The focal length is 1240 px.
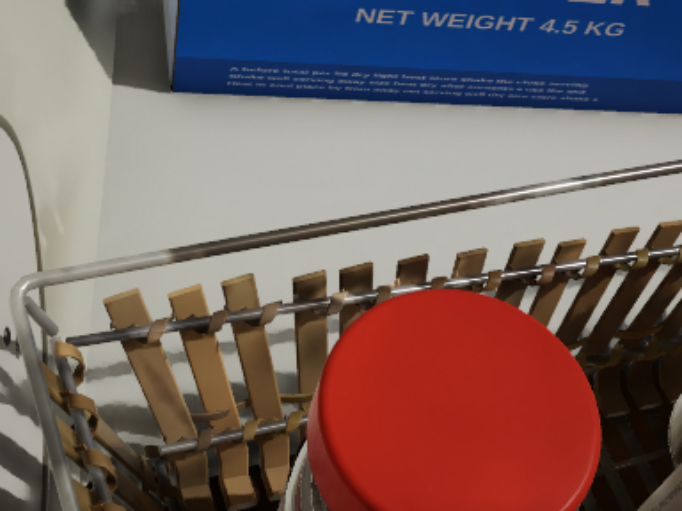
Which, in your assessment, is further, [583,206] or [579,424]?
[583,206]

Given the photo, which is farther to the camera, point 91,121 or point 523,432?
point 91,121

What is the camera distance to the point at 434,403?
271 millimetres

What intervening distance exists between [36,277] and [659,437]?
0.228 metres

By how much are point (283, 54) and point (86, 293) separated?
117mm

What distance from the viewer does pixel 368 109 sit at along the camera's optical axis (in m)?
0.487

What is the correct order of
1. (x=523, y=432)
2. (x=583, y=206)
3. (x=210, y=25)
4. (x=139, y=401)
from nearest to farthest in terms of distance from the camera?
(x=523, y=432) → (x=139, y=401) → (x=210, y=25) → (x=583, y=206)

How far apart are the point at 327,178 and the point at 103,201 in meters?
0.083

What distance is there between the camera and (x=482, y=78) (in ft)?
1.583

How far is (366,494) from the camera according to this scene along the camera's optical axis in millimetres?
257

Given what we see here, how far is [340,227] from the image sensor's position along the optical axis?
0.333 meters

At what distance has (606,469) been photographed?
41.4 centimetres

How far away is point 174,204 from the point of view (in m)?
0.447

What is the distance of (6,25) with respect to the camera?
1.273 ft

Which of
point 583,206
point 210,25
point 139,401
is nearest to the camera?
point 139,401

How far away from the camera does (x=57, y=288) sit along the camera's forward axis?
15.53 inches

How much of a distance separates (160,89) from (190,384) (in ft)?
0.415

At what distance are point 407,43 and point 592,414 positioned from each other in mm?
219

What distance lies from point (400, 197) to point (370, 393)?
0.666 feet

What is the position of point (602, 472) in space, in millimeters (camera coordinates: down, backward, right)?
(73, -413, 88)

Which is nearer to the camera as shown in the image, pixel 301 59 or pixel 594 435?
pixel 594 435

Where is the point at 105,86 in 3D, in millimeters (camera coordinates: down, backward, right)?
(-64, -465, -88)

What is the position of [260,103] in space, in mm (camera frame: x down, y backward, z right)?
(-59, -479, -31)
